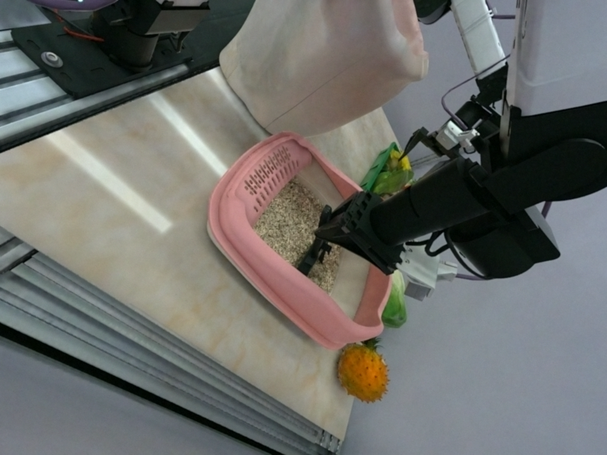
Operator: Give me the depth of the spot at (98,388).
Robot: 10.6in
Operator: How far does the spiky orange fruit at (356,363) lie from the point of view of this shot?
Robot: 17.9in
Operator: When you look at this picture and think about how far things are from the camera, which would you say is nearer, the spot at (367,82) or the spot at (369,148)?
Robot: the spot at (367,82)
